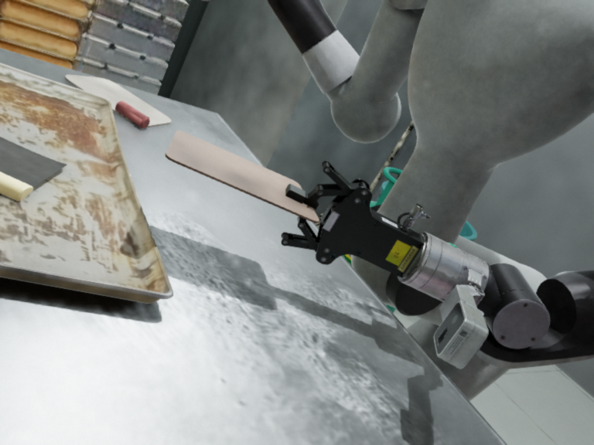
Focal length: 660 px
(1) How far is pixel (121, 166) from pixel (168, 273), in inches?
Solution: 7.3 inches
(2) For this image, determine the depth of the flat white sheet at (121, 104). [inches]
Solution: 36.4 inches
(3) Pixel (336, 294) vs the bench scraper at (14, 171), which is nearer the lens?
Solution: the bench scraper at (14, 171)
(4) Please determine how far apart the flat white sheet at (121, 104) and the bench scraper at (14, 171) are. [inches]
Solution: 12.3 inches
